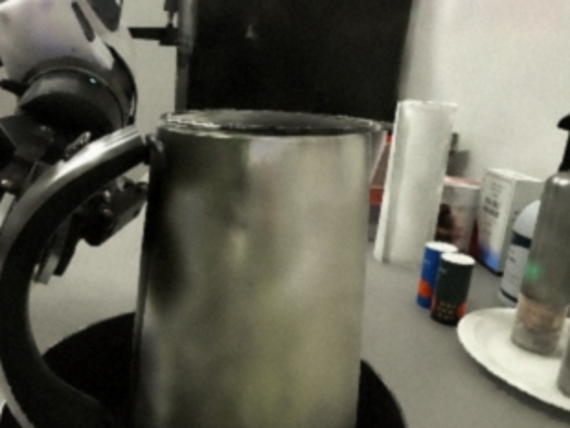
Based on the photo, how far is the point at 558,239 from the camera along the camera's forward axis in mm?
568

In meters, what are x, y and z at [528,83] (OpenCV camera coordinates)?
(0.430, -0.236, 0.906)

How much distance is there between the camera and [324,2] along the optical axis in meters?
1.41

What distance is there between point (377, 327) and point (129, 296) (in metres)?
0.33

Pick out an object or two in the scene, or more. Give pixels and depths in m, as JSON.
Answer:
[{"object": "metal kettle", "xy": [245, 333], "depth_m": 0.219}, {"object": "white paper towel roll", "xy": [410, 177], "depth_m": 0.810}]

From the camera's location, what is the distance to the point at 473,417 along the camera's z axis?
47.9 centimetres

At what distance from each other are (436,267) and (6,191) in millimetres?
572

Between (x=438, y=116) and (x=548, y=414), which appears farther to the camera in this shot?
(x=438, y=116)

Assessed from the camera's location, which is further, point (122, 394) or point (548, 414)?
point (548, 414)

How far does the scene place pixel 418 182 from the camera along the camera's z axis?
2.650 feet

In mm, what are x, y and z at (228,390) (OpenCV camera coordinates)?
(-27, 83, 224)

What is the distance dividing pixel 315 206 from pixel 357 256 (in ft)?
0.14

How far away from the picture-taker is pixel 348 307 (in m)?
0.24

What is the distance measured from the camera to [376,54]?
4.798 ft

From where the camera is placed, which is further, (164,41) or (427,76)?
(427,76)

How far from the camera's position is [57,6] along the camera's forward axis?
0.31 m

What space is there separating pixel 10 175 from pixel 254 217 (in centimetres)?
14.2

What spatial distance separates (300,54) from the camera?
143.8 centimetres
